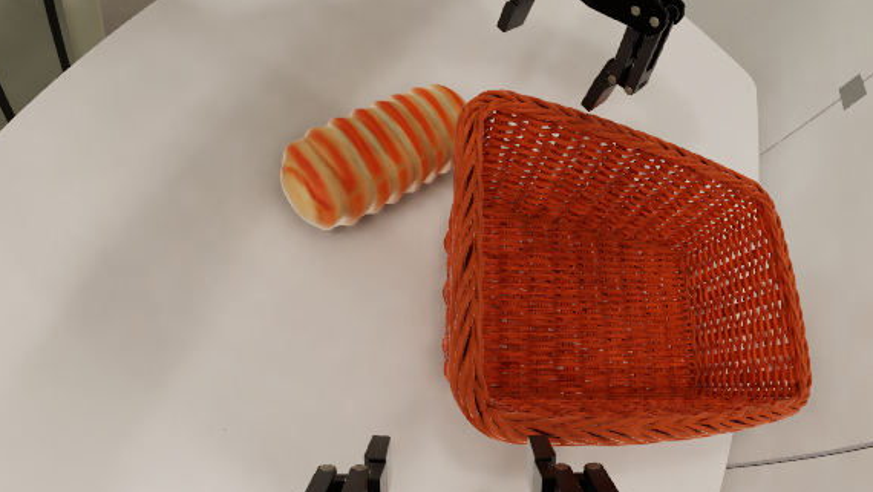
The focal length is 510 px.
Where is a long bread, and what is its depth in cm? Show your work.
Position in the image: (403, 137)
Opposite edges: (358, 108), (398, 200)
Span in pixels = √((398 − 358)² + (200 − 108)²) = 100 px
True span ≈ 6.2 cm
Depth = focal length × true span ÷ span in pixels = 510 × 6.2 ÷ 100 = 31.6 cm
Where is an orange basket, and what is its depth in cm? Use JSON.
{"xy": [478, 385], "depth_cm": 20.3}
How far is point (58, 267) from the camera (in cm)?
22.8
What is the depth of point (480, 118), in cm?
27.1
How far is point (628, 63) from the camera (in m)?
0.236
